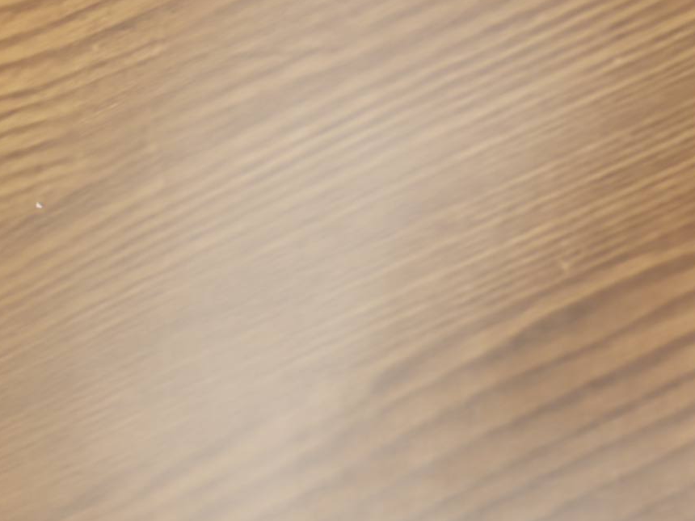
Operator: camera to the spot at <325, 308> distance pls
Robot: 22.7 cm.
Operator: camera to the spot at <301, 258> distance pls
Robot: 22.8 cm.
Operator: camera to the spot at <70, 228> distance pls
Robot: 23.7 cm.
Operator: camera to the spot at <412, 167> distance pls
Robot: 22.3 cm.
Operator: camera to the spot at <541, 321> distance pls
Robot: 21.9 cm.
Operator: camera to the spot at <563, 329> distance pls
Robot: 21.8 cm.
